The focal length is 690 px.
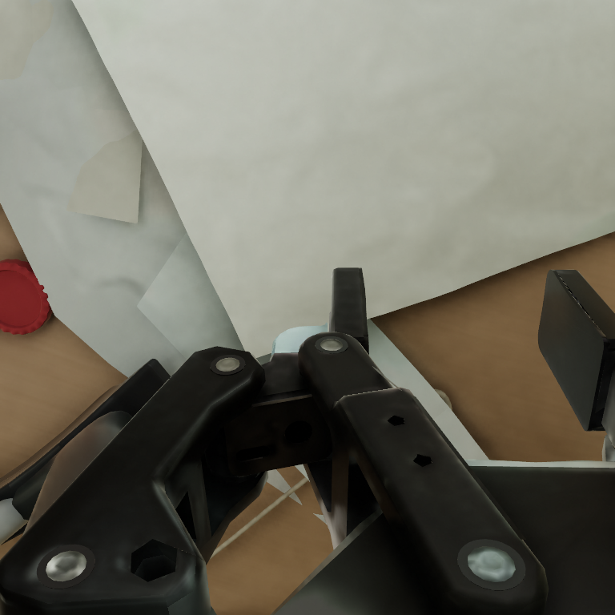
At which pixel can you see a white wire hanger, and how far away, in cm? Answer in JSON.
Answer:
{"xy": [252, 523], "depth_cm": 31.1}

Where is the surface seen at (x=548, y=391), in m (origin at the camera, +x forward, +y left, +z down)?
(0.281, -0.098, 0.034)

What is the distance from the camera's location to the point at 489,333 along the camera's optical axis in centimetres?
27.4

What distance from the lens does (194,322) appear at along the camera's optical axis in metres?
0.284

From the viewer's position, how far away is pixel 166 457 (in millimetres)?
96

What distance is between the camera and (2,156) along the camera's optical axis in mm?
262

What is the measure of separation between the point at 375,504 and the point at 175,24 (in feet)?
0.567

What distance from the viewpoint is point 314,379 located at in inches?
4.51

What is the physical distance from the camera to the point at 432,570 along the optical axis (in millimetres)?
73

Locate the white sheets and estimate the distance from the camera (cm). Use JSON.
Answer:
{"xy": [97, 180], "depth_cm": 26.4}

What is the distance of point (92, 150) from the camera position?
260 mm

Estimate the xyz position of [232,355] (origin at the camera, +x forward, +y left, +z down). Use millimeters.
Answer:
(120, 13, 8)

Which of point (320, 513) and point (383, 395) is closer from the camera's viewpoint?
point (383, 395)

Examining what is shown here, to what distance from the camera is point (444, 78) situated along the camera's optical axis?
0.222 m

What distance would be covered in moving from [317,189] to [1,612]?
0.179m

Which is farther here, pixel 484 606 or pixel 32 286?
pixel 32 286

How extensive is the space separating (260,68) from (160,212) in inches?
2.97

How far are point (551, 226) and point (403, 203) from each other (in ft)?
0.182

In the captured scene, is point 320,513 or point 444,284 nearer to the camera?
point 444,284
